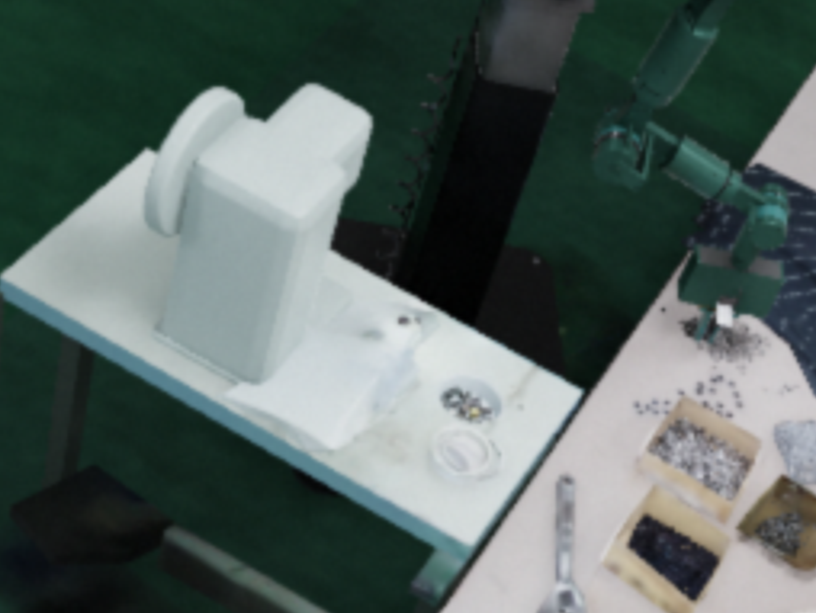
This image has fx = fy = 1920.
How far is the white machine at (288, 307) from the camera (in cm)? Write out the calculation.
Physical span ≈ 53.3 cm
Edge pixels: (213, 86), (336, 449)
Span in the image = √((336 - 213)² + (449 - 86)²) = 383 px
Distance = focal length · physical span / span in the image = 1920 · 53.3 / 383 = 267.2 cm
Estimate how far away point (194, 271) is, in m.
2.699
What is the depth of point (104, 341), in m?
2.813
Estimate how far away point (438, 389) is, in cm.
295.4
